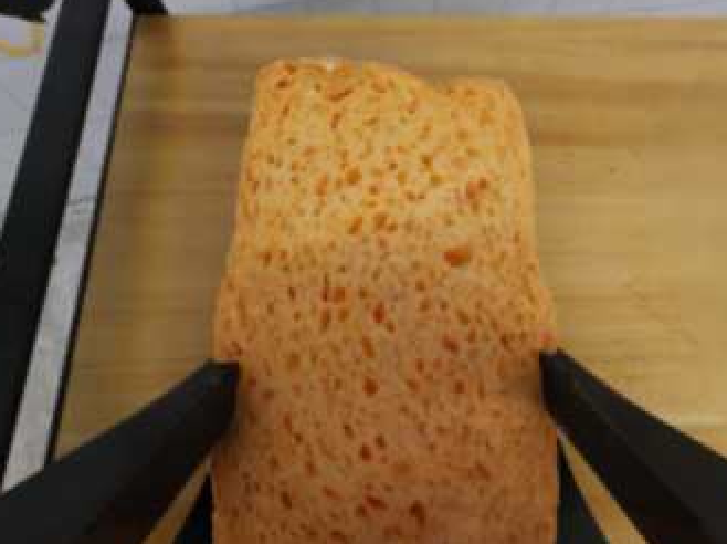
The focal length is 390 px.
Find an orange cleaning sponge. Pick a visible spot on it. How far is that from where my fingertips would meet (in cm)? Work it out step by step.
Where the fingertips would meet: at (390, 342), depth ≈ 9.7 cm
Orange cleaning sponge: at (416, 246), depth ≈ 7.7 cm
Ahead = object depth - fingertip depth = 7.7 - 9.7 = -2.0 cm
Right of the fingertips ≈ 0.5 cm
Down from the fingertips ≈ -2.2 cm
Total distance = √(ahead² + right² + down²) = √((-2.0)² + 0.5² + (-2.2)²) = 3.0 cm
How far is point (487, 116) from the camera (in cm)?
8.2
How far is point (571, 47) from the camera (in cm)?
14.2
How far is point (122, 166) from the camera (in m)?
0.123
